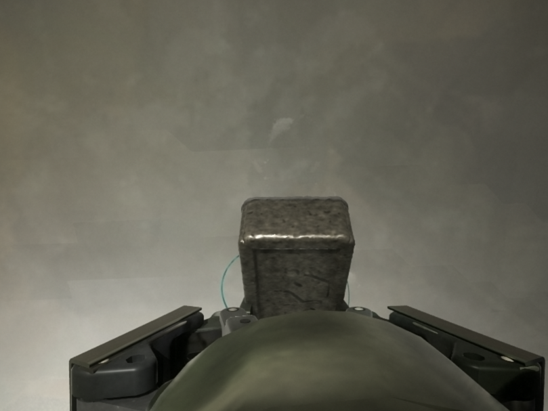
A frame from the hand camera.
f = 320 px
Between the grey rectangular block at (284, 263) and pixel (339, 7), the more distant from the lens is pixel (339, 7).
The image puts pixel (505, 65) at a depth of 33 centimeters.
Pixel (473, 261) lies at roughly 38 centimeters from the camera.
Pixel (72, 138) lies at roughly 36 centimeters from the camera.
